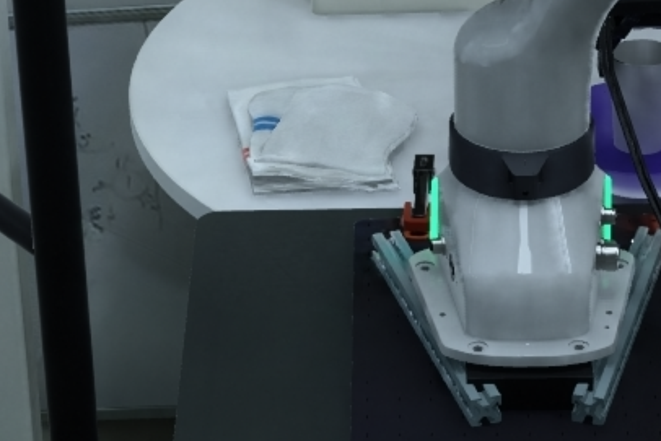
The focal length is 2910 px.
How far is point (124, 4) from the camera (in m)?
3.680
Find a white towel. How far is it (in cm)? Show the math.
Position in the image: (345, 119)
Endpoints: (250, 116), (407, 136)
Apparent size = √((407 - 250)² + (136 - 116)²) = 158 px
Real size ≈ 16.4 cm
Distance from the camera = focal length × real size / apparent size = 2910 × 16.4 / 158 = 302.1 cm
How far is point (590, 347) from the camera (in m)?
2.311
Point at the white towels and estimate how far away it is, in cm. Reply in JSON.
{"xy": [303, 178], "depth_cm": 294.3}
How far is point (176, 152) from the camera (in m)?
3.039
